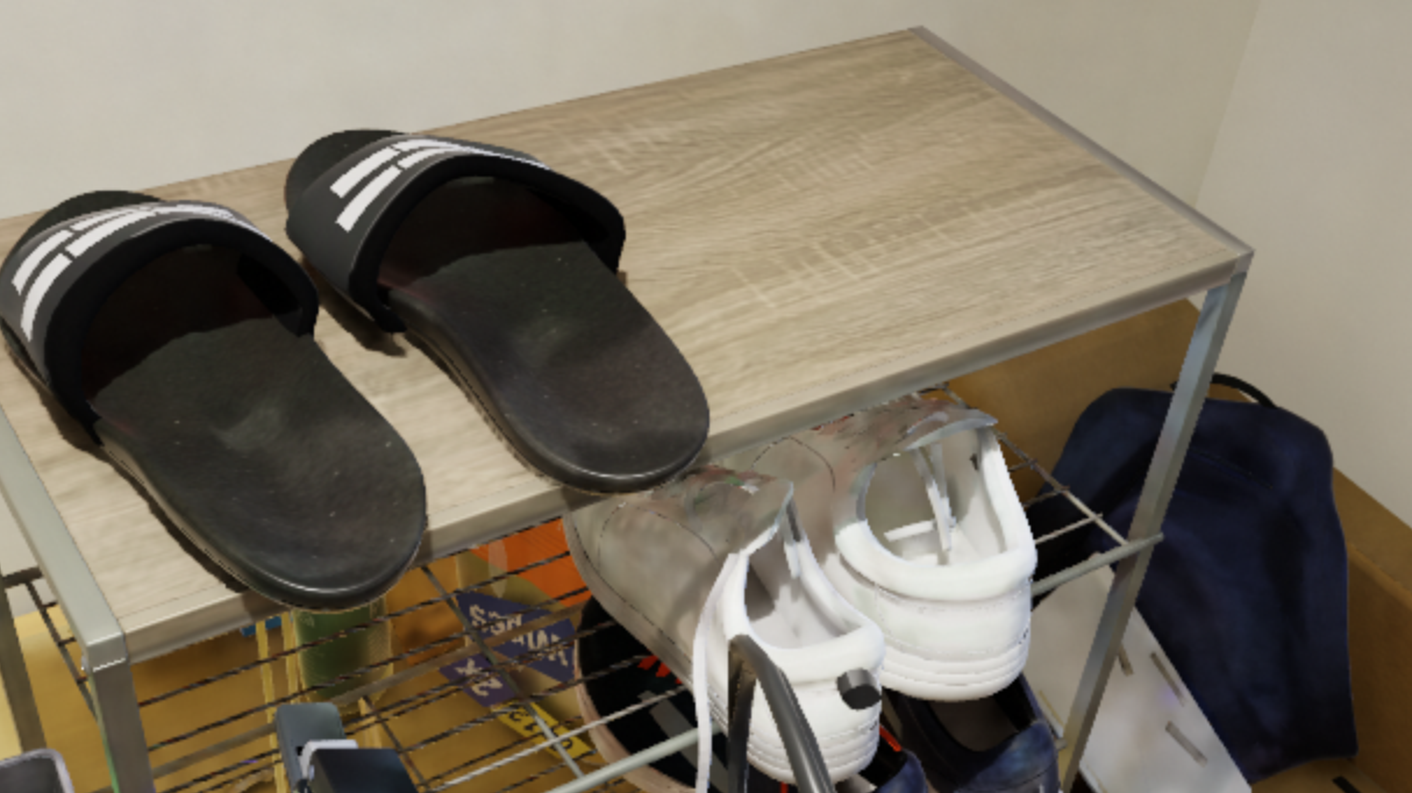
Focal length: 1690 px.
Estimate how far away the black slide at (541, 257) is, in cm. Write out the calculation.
Physical span ≈ 10.7 cm
Opposite edges: (446, 363), (599, 193)
Span in the image = √((599 - 446)² + (363 - 193)²) = 229 px
Depth = focal length × physical span / span in the image = 1690 × 10.7 / 229 = 79.0 cm
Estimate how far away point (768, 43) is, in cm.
155.1
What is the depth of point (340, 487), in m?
0.660
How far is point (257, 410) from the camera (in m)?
0.689
